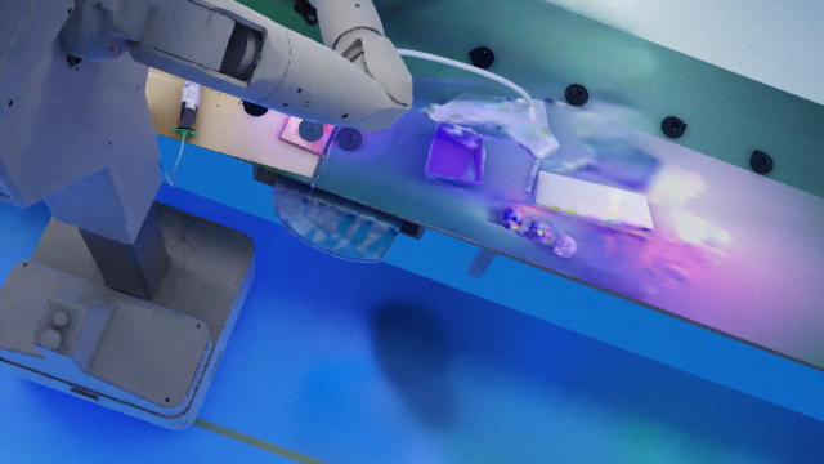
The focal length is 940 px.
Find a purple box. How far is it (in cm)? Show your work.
Pixel: (447, 154)
Edge pixels: (453, 180), (463, 127)
Span in pixels = √((463 − 453)² + (180 − 127)²) = 54 px
True span ≈ 11.3 cm
Depth = focal length × true span / span in pixels = 940 × 11.3 / 54 = 196.7 cm
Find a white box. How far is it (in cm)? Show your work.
Pixel: (550, 191)
Edge pixels: (534, 187), (649, 215)
Span in pixels = √((649 − 534)² + (215 − 187)²) = 118 px
True span ≈ 25.8 cm
Depth = focal length × true span / span in pixels = 940 × 25.8 / 118 = 205.5 cm
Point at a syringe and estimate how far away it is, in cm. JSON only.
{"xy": [192, 105], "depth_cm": 195.1}
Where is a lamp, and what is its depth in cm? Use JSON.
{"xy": [506, 83], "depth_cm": 191.3}
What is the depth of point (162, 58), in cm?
113.9
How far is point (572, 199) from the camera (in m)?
2.011
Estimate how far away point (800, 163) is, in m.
2.155
